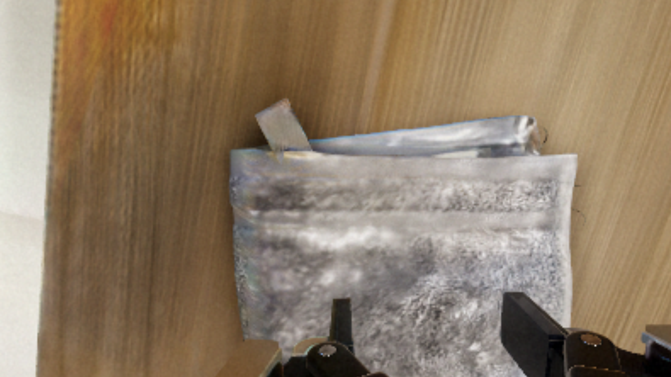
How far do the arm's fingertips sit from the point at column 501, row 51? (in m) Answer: 0.144m away.
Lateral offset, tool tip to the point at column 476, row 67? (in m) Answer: My estimate is 0.038m right.
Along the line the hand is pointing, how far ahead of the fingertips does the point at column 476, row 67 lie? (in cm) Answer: The point at column 476, row 67: 8.1cm.
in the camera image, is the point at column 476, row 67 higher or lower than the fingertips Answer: In the camera image, the point at column 476, row 67 appears higher than the fingertips.
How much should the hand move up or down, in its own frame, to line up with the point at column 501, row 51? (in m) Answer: The gripper should go 0.108m up.
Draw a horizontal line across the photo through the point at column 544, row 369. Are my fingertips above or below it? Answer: In the photo, the fingertips are above the point at column 544, row 369.
